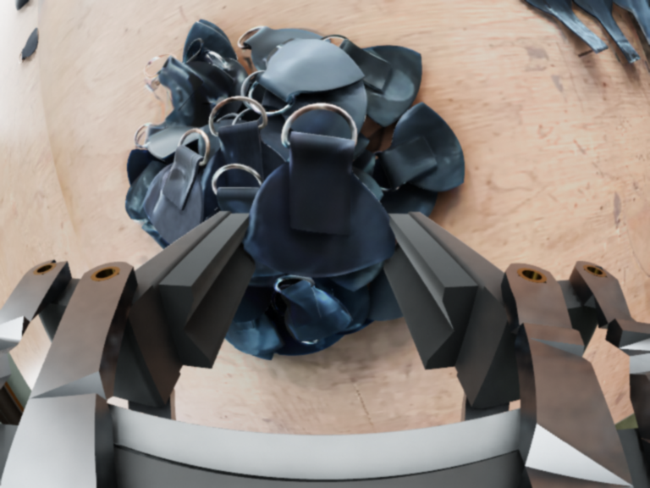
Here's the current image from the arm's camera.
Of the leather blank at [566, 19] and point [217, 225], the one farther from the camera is the leather blank at [566, 19].
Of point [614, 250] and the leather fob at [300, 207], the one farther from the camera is point [614, 250].
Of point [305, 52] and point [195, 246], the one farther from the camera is point [305, 52].
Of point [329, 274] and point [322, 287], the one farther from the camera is point [322, 287].
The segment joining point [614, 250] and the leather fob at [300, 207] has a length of 234 mm.
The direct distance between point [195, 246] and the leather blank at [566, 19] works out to 253 mm.
